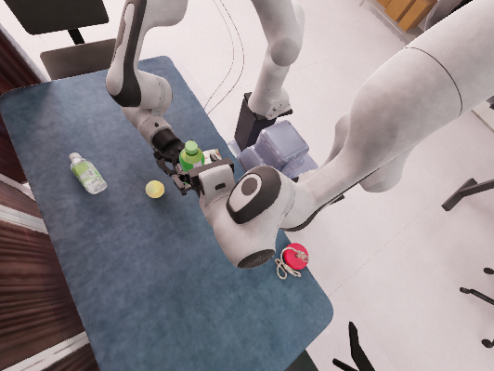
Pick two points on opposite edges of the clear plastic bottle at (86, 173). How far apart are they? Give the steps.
Physical span: about 14.9 cm
Edges: (74, 157), (100, 191)
Span in pixels = sqrt((100 - 74)^2 + (191 - 157)^2) = 43 px
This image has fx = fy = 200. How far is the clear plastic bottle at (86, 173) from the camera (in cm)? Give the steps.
Distance from the camera = focal length * physical span / span in pixels = 200 * 14.9 / 43 = 69.3 cm
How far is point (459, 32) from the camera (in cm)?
20.8
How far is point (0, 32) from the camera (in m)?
0.705
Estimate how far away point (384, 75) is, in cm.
24.6
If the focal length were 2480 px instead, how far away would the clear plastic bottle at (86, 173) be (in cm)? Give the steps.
Distance from the camera = focal length * physical span / span in pixels = 2480 * 14.9 / 43 = 859.3 cm
